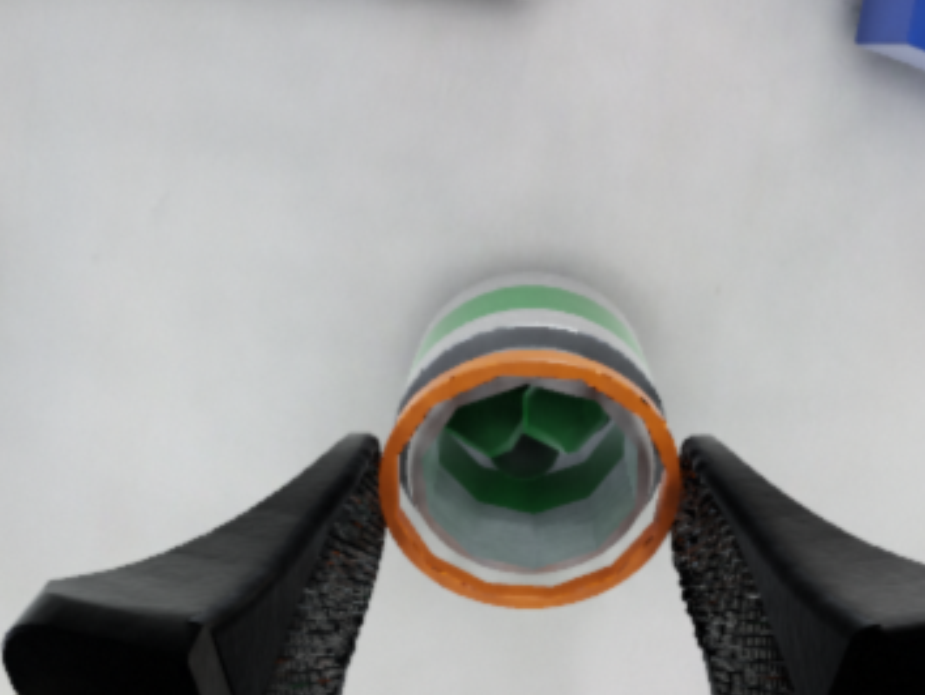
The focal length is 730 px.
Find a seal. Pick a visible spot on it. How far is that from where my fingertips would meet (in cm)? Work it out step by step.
Where the fingertips would meet: pixel (529, 482), depth ≈ 12.3 cm
Seal: pixel (476, 591), depth ≈ 12.7 cm
Forward = object depth − fingertip depth = 12.7 − 12.3 = 0.4 cm
Right of the fingertips ≈ -0.9 cm
Down from the fingertips ≈ 2.2 cm
Distance = √(forward² + right² + down²) = √(0.4² + (-0.9)² + 2.2²) = 2.4 cm
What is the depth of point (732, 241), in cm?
15.3
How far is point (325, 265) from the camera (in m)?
0.16
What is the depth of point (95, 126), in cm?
15.1
